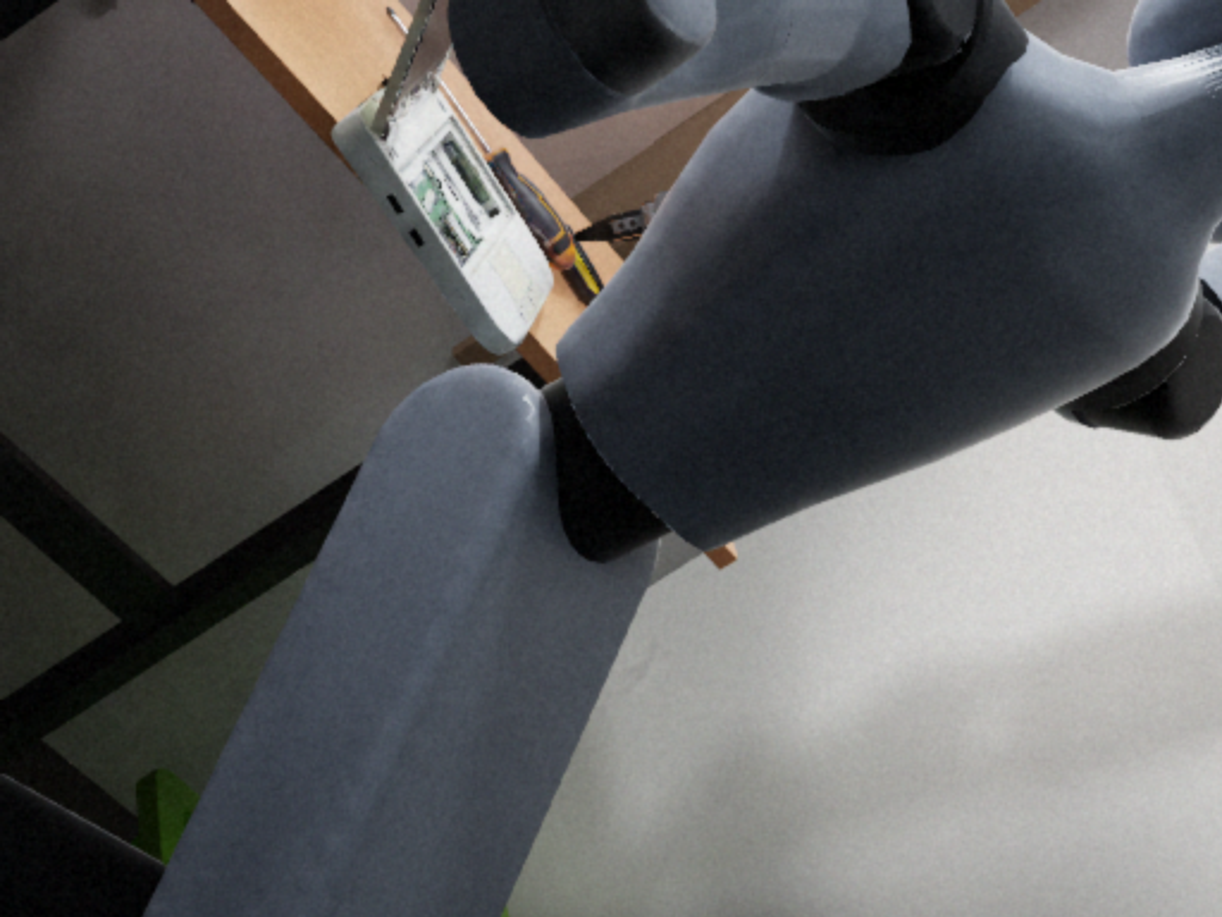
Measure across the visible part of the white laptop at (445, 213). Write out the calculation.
Actual span: about 21.2 cm
Opposite edges: (385, 76), (506, 352)
Span in the image = sqrt((506 - 385)^2 + (352 - 76)^2) = 301 px
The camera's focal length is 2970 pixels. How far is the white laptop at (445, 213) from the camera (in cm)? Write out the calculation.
Distance from the camera = focal length * actual span / span in the image = 2970 * 21.2 / 301 = 209.2 cm
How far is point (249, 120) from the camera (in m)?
2.611
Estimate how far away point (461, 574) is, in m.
1.849
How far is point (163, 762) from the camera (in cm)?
304.3
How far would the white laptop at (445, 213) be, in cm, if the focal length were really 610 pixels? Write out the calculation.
Distance from the camera = focal length * actual span / span in the image = 610 * 21.2 / 301 = 43.0 cm
